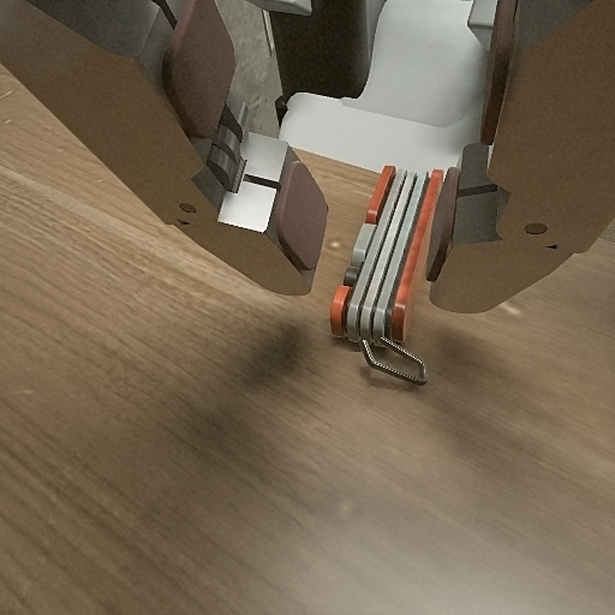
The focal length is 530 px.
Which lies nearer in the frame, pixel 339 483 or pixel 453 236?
pixel 453 236

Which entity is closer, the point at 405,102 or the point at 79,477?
the point at 79,477

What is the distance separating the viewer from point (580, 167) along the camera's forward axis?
0.101 metres

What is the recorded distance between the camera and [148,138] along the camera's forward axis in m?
0.120

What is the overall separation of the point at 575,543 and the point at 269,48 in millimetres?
1518

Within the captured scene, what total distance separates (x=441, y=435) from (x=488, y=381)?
3.1 cm

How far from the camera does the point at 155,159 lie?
0.127 meters

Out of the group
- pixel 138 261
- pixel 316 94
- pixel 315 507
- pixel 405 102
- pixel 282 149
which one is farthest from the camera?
pixel 316 94

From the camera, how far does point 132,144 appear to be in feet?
0.404

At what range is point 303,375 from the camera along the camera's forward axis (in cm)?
22.1

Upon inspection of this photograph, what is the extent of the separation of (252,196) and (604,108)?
0.096 metres

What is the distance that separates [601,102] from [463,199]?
5.8cm

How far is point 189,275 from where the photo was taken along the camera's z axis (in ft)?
0.889

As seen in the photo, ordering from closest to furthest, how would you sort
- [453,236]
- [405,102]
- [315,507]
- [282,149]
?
[453,236] → [282,149] → [315,507] → [405,102]

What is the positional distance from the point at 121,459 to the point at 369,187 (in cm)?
19.1

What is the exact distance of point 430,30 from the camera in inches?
20.08

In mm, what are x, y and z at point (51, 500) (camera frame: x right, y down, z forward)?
(-97, 73, 199)

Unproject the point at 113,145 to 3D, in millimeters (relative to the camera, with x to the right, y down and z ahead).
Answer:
(-46, -38, 125)

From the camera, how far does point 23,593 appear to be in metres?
0.178

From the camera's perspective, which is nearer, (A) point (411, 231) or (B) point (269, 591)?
(B) point (269, 591)

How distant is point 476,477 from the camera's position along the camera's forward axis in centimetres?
18.4

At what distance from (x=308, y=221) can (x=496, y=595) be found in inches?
5.10

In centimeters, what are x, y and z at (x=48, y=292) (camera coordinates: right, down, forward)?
(-13.6, -0.8, 27.7)
